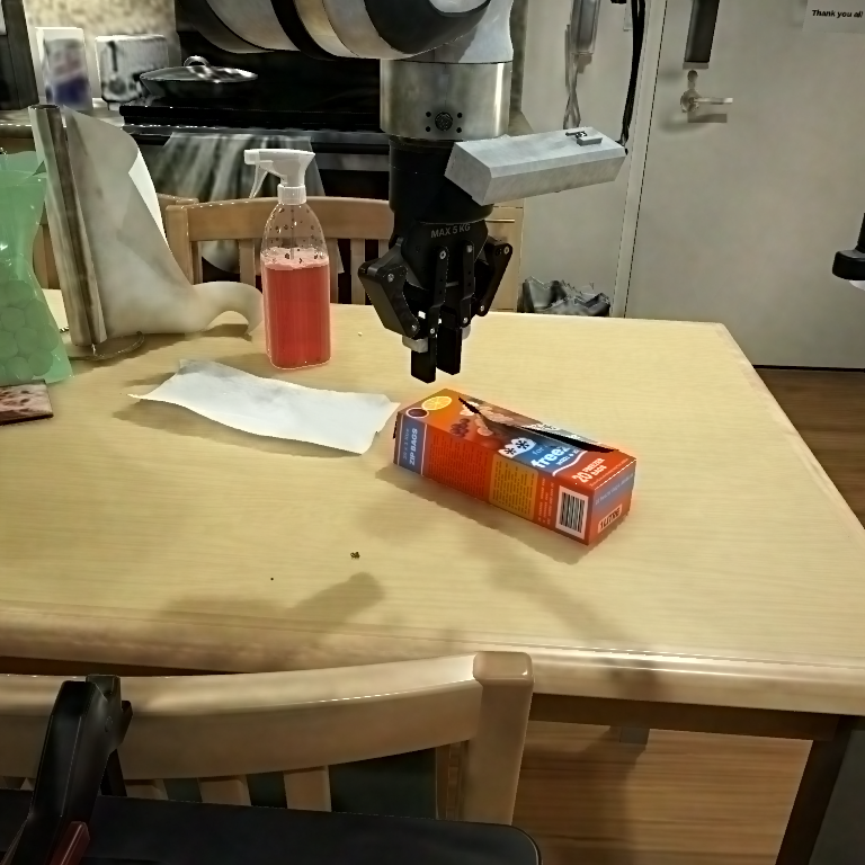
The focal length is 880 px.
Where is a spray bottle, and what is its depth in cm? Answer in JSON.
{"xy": [296, 299], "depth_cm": 101.9}
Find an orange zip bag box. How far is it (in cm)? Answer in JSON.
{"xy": [529, 483], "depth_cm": 75.5}
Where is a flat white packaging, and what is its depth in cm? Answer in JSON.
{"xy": [281, 410], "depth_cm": 95.4}
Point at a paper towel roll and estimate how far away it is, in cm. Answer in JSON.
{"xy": [101, 283], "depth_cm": 109.8}
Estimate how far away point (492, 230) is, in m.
2.355
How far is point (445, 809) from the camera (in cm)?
135.1
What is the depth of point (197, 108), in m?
2.149
